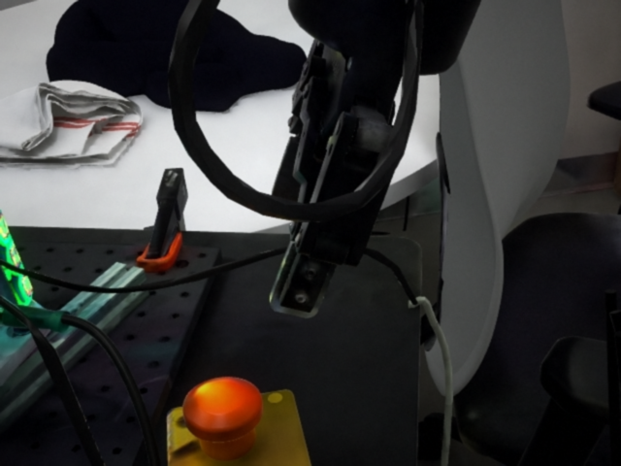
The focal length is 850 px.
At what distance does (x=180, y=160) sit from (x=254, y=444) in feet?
1.824

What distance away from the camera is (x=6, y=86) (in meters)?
1.167

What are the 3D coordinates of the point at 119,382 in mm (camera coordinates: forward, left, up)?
(550, 123, -96)

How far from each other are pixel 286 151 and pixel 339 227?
0.120 m

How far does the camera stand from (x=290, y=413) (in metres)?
0.460

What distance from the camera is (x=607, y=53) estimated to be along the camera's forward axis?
206.9 centimetres

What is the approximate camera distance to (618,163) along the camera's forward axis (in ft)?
7.191

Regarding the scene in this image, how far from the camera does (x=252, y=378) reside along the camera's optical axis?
561 mm

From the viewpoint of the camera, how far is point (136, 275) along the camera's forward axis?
607 mm

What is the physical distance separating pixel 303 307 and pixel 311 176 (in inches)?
2.28

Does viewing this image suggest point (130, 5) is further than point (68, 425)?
Yes

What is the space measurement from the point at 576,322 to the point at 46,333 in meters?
0.762

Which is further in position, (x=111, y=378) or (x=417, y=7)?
(x=111, y=378)

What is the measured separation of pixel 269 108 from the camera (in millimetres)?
1054

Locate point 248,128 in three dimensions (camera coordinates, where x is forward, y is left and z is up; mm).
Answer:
(1009, 73, 124)

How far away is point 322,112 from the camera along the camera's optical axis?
0.351 meters

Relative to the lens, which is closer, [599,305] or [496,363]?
[496,363]
